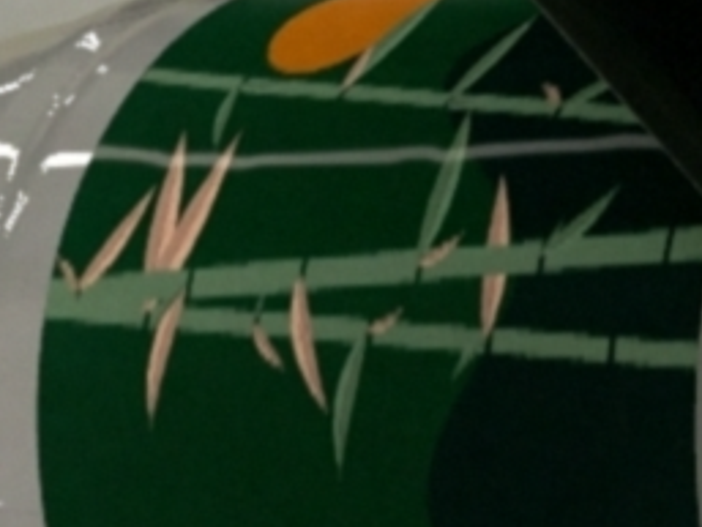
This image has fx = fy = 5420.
- camera range to the spot at pixel [217, 217]: 0.356 meters
- camera range to the spot at pixel [331, 375]: 0.346 meters
- camera range to the spot at pixel [263, 135]: 0.358 meters
- camera range to the spot at pixel [391, 197]: 0.347 meters
- camera range to the spot at pixel [408, 208]: 0.346 meters
- camera range to the spot at pixel [288, 307]: 0.349 meters
